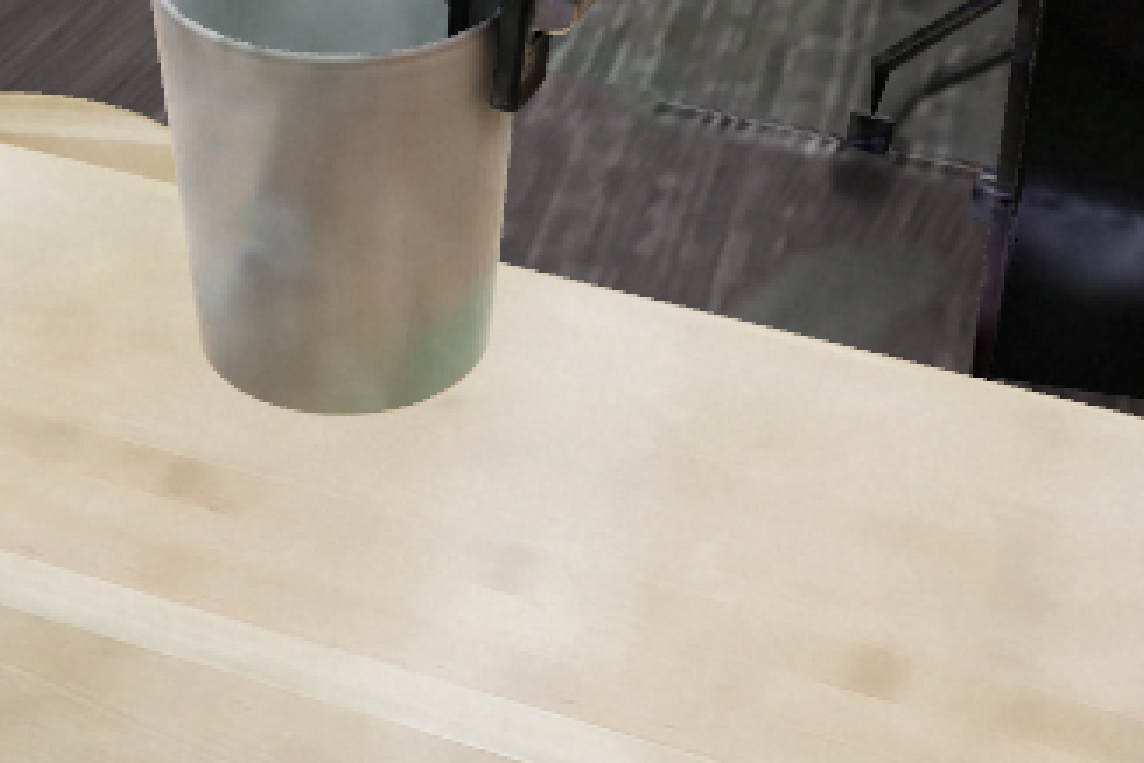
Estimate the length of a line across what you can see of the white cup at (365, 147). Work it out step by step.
True size ≈ 9.0 cm
Edges: (175, 174), (510, 127)
Size in the image = √((510 - 175)² + (174 - 127)²) = 338 px
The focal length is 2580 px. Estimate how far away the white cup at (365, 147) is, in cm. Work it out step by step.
Distance = focal length · true size / size in the image = 2580 · 9.0 / 338 = 68.7 cm
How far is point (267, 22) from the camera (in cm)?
72.8
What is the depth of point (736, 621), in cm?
94.8
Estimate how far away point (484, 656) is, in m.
0.928
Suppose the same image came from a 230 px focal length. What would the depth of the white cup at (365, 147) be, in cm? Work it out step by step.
Distance = focal length · true size / size in the image = 230 · 9.0 / 338 = 6.1 cm
